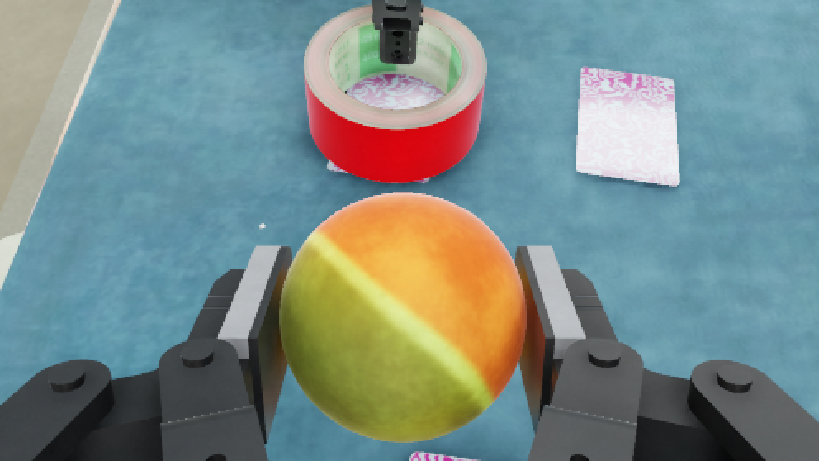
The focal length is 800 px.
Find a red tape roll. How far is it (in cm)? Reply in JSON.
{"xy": [385, 149], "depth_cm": 42.2}
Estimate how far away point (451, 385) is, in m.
0.137
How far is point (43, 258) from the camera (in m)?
0.412
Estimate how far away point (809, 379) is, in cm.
38.5
